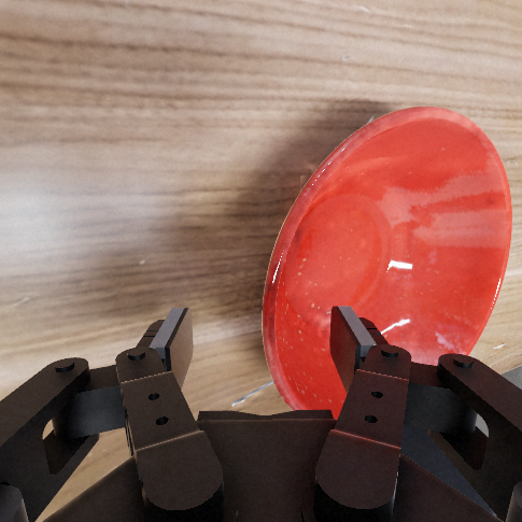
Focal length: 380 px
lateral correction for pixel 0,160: left
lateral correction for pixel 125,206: left
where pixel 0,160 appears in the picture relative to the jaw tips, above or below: above
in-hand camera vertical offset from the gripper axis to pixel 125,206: up: 4.7 cm
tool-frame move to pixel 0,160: left: 9.6 cm, then up: 6.6 cm, then forward: 0.5 cm
